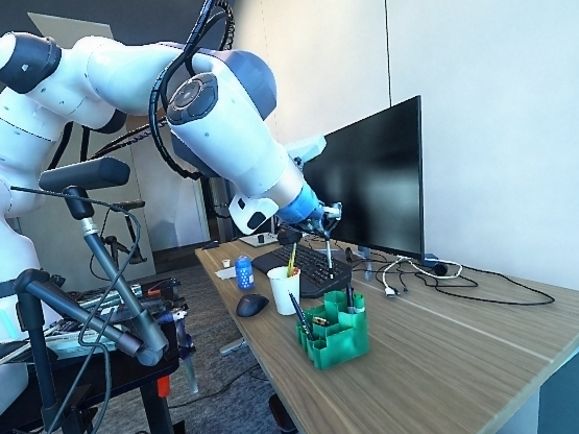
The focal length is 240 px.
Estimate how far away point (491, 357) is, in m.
0.409
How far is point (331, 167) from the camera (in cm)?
91.7
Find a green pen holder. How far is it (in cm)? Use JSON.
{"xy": [331, 341], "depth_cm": 42.4}
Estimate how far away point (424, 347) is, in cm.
44.9
